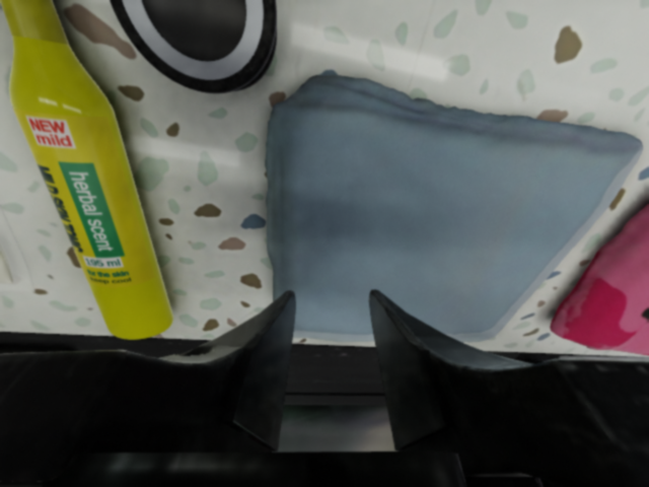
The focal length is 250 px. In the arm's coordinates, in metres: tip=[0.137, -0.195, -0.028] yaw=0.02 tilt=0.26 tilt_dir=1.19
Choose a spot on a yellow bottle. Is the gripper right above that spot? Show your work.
Yellow bottle: at (110, 216)
Where the gripper would land: (325, 236)
Gap right in the image ≈ -0.126 m
Gap up in the image ≈ 0.037 m
Image right, in the arm's axes = (cos(yaw), sin(yaw)) = (cos(0.02), sin(0.02)) = (1.000, 0.020)
Image up, in the arm's axes = (-sin(yaw), cos(yaw)) = (-0.020, 1.000)
Move = gap right × image right + gap up × image up = -0.126 × (1.000, 0.020) + 0.037 × (-0.020, 1.000) = (-0.127, 0.034) m
New position = tip + move = (0.137, -0.195) + (-0.127, 0.034) = (0.010, -0.161) m
Distance to move = √((-0.127)² + 0.034²) = 0.131 m
Lined up (within 0.02 m)? 0.131 ≥ 0.02, so no
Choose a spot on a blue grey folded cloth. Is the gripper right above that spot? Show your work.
Blue grey folded cloth: at (383, 196)
Where the gripper would land: (325, 236)
Gap right in the image ≈ 0.043 m
Gap up in the image ≈ 0.029 m
Image right, in the arm's axes = (cos(yaw), sin(yaw)) = (cos(0.02), sin(0.02)) = (1.000, 0.020)
Image up, in the arm's axes = (-sin(yaw), cos(yaw)) = (-0.020, 1.000)
Move = gap right × image right + gap up × image up = 0.043 × (1.000, 0.020) + 0.029 × (-0.020, 1.000) = (0.042, 0.030) m
New position = tip + move = (0.137, -0.195) + (0.042, 0.030) = (0.179, -0.165) m
Distance to move = √(0.042² + 0.030²) = 0.052 m
Lined up (within 0.02 m)? 0.052 ≥ 0.02, so no
